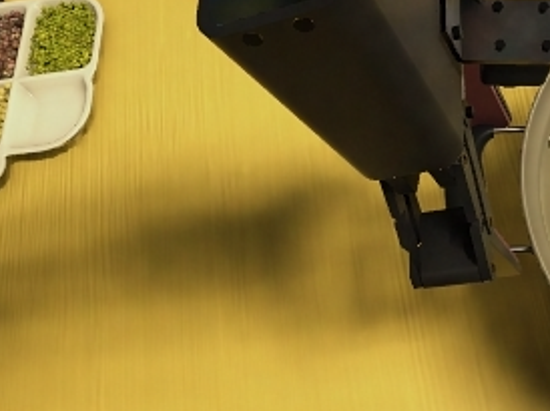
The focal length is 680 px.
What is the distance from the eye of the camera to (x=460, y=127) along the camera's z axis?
0.227 metres

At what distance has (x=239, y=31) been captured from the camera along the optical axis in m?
0.169

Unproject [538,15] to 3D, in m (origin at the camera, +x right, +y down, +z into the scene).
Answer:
(0.092, -0.067, 0.230)

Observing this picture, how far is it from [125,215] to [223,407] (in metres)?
0.185

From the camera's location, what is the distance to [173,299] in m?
0.539

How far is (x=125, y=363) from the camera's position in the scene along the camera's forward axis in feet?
1.731

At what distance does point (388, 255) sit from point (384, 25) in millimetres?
347

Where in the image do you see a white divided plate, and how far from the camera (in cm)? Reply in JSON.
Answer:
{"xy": [41, 113], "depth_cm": 65.3}

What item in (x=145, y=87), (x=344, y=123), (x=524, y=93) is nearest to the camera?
(x=344, y=123)

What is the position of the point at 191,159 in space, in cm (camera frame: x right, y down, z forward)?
(-6.7, -3.8, 59.0)

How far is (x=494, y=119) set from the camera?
14.06 inches

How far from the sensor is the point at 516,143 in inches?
20.11

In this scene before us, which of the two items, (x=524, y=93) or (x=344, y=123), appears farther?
(x=524, y=93)

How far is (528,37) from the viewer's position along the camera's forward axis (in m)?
0.227

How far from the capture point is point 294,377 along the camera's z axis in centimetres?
48.4

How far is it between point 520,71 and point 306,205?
319 mm
